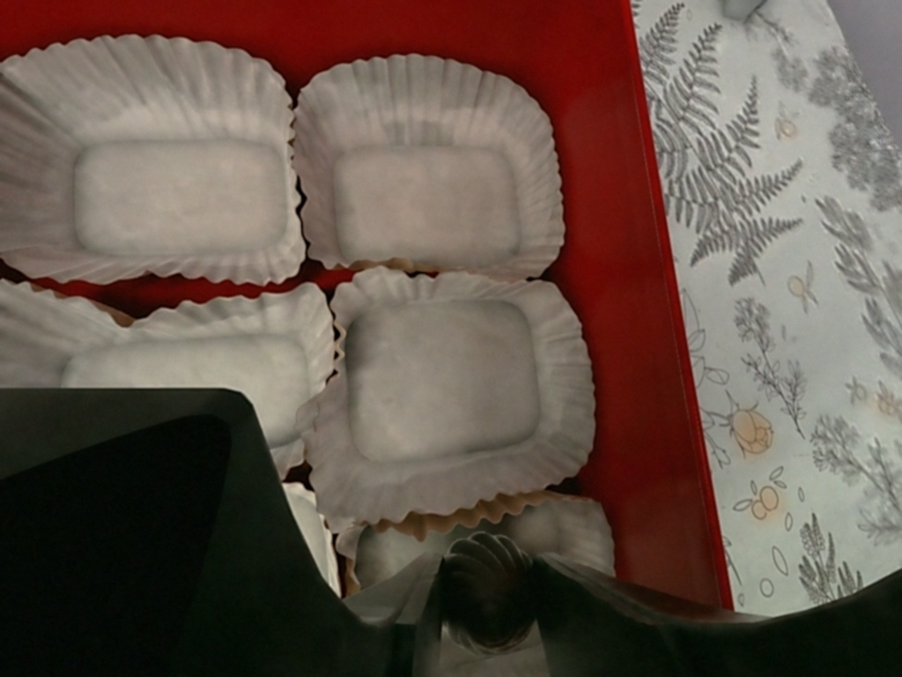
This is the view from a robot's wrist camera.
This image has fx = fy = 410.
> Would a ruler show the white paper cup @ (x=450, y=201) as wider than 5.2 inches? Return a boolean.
False
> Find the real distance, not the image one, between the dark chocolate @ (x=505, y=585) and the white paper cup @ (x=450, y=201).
roughly 4.8 inches
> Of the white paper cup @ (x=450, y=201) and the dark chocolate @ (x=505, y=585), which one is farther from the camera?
That's the white paper cup.
